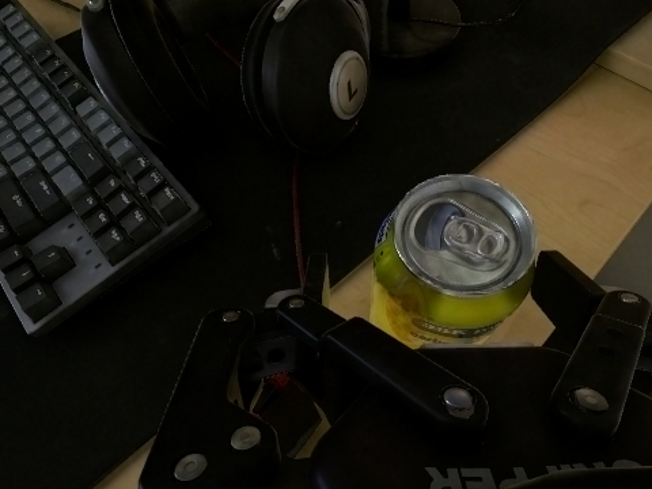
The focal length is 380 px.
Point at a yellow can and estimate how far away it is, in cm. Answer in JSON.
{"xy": [466, 272], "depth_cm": 13.8}
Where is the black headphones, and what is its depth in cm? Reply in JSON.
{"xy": [290, 4], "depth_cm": 23.6}
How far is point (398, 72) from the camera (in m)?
0.350
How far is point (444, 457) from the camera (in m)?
0.070
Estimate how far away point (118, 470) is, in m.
0.223
